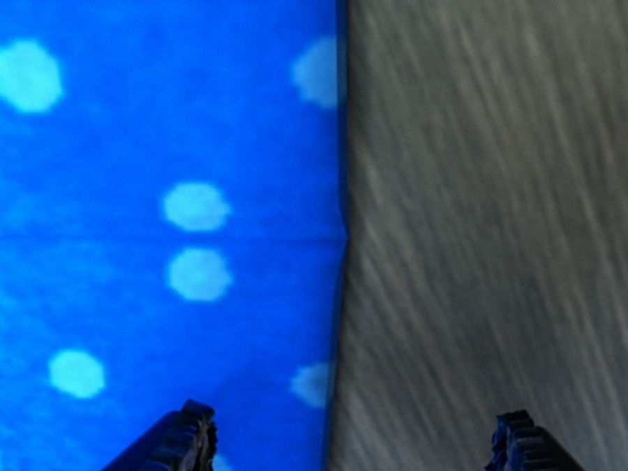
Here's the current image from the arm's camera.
**Question:** Are the gripper and the point at (190, 358) aligned to within 0.51 inches? (yes/no)
**Answer:** No.

**Question:** how far the point at (31, 221) from gripper fingers
[inches]
**Answer:** 2.1 inches.

**Question:** from the fingertips, is the point at (451, 465) under 3.2 inches away
(yes/no)
**Answer:** Yes.

**Question:** how far is the point at (190, 358) in front of gripper along the direction its pointing
[inches]
**Answer:** 0.8 inches.

